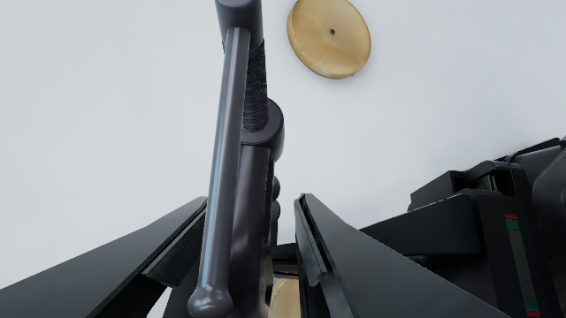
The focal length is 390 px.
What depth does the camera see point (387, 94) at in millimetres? around 408 millimetres
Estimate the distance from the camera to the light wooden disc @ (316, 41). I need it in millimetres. around 370 millimetres
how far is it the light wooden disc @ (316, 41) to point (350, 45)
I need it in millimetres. around 39 millimetres
